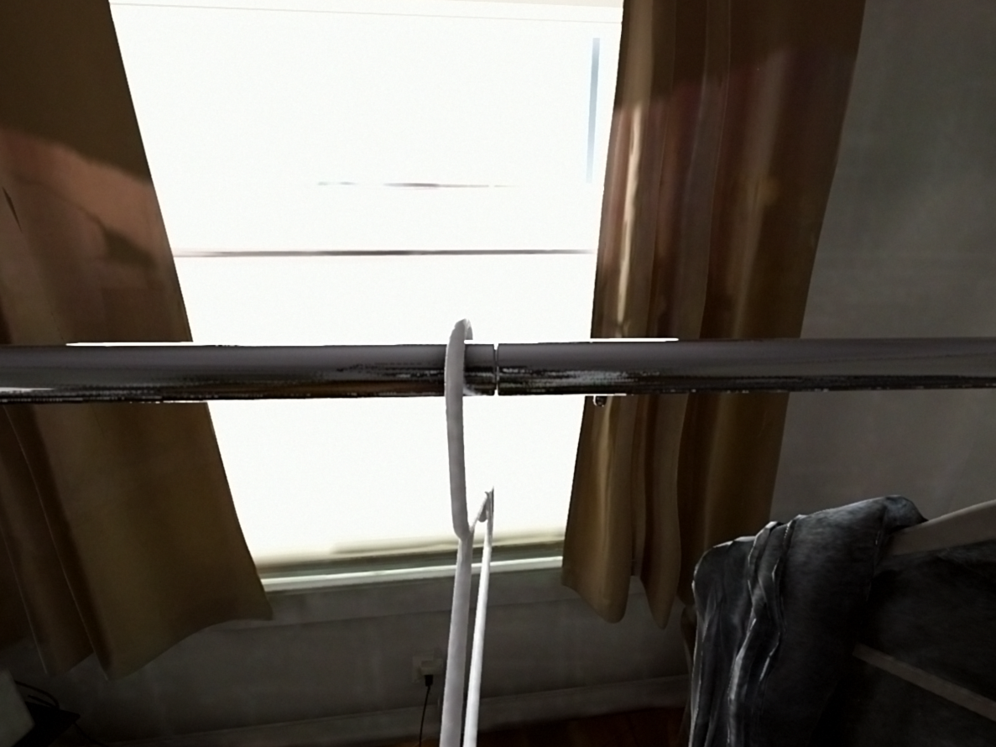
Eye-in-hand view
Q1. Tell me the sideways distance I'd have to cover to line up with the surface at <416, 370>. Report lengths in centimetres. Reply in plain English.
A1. Taken left-right from the claw, the surface at <416, 370> is located 3 centimetres left.

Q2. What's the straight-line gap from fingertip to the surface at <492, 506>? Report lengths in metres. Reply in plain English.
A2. The separation between the fingertips and the surface at <492, 506> measures 0.37 metres.

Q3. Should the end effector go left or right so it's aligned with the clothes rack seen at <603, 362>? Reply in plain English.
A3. To reach the clothes rack seen at <603, 362>, the hand has to go right.

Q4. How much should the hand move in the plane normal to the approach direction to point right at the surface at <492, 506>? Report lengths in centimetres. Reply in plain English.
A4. To center the surface at <492, 506> on the tool axis, the gripper moves 1 centimetre left and 7 centimetres down.

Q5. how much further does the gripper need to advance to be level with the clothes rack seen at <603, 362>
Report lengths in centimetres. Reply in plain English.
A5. Projected onto the approach axis, the distance from the fingertips to the clothes rack seen at <603, 362> comes to 10 centimetres.

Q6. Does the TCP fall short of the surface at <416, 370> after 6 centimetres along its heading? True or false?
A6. true

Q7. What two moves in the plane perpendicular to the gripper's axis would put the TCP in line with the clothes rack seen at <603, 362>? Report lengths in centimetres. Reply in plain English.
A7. To line the gripper up with the clothes rack seen at <603, 362> in its own frame, it should move 5 centimetres right and 7 centimetres up.

